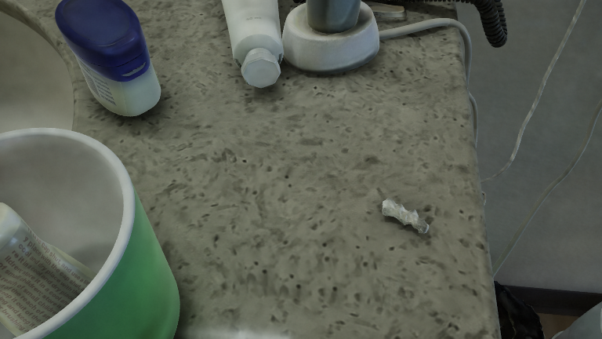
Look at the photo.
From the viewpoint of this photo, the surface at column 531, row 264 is 0.93 m away.
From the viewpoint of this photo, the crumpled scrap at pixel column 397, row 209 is 0.24 m away.
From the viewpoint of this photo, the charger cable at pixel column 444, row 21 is 0.32 m away.
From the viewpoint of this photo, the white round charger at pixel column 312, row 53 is 0.29 m away.
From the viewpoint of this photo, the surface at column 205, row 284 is 0.22 m away.
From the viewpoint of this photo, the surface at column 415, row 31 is 0.32 m away.
